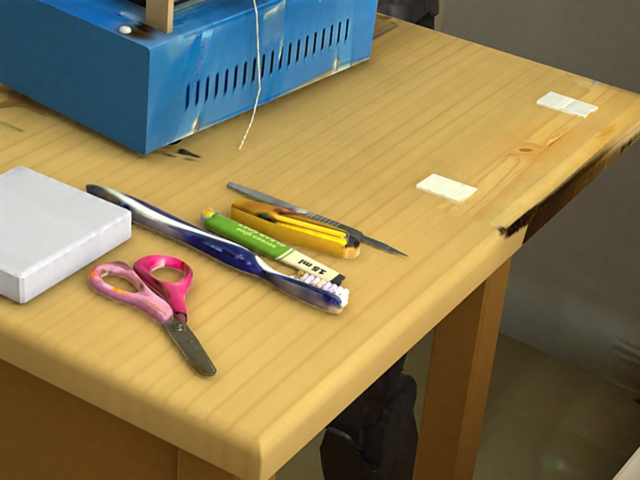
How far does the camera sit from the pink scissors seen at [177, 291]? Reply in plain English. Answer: The camera is separated from the pink scissors seen at [177, 291] by 78.2 cm.
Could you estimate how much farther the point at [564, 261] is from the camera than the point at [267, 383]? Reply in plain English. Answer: In this image, the point at [564, 261] is behind the point at [267, 383] by roughly 129.0 cm.
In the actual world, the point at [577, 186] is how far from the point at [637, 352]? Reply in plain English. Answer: The distance of the point at [577, 186] from the point at [637, 352] is about 107.4 cm.
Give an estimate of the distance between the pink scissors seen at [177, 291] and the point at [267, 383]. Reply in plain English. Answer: The 3D distance between the pink scissors seen at [177, 291] and the point at [267, 383] comes to 8.9 cm.
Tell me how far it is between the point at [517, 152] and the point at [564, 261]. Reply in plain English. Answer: A straight line from the point at [517, 152] to the point at [564, 261] would be 105.7 cm long.
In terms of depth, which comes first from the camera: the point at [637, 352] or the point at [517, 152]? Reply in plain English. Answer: When the point at [637, 352] and the point at [517, 152] are compared by distance to the camera, the closer is the point at [517, 152].
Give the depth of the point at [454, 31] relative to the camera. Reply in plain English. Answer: In camera coordinates, the point at [454, 31] has a depth of 198.1 cm.
